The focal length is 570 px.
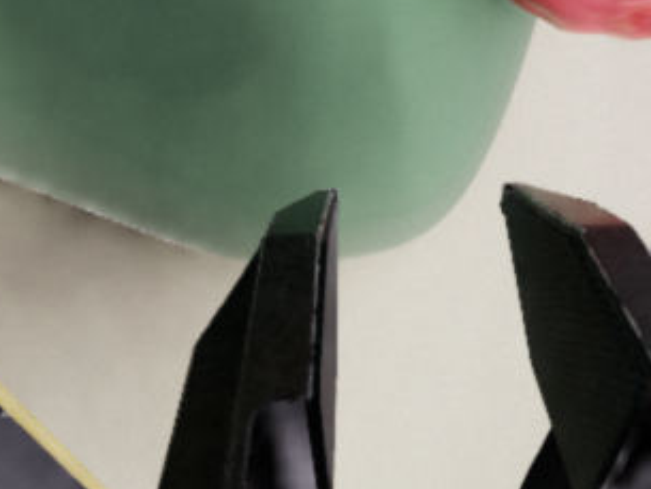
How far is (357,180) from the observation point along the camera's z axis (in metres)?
0.144

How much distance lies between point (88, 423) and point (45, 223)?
0.133 feet

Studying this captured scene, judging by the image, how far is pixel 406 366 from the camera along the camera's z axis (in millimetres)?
193

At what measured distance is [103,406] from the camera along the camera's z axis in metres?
0.113

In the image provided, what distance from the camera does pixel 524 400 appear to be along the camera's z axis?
0.933 ft

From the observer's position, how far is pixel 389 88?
144 millimetres

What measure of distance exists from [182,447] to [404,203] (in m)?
0.116

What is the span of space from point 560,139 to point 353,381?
0.480ft

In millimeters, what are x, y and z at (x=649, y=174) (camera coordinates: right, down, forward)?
(208, -45, 360)

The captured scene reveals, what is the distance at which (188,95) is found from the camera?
0.339ft

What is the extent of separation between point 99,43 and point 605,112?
0.256m

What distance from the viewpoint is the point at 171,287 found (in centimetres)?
11.8

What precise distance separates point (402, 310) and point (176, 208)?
0.315ft

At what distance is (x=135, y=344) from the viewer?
4.52 inches

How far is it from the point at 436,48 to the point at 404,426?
127mm

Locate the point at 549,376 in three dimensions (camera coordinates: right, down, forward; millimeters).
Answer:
(32, 19, 81)

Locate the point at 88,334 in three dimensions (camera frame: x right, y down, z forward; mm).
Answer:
(-44, 17, 107)

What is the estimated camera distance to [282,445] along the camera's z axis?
6.0 centimetres
